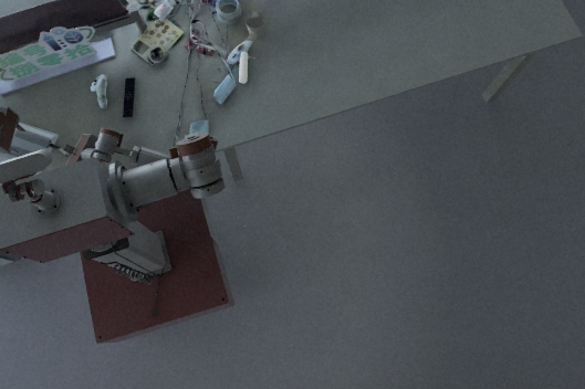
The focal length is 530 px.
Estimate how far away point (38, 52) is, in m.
2.047
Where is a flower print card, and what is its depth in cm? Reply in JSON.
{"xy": [168, 35], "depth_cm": 217.7}
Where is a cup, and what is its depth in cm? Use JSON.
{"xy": [254, 27], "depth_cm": 215.4}
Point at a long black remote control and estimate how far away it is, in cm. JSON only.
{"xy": [131, 94], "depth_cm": 209.2}
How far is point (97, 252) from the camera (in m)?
1.731
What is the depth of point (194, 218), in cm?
234.9
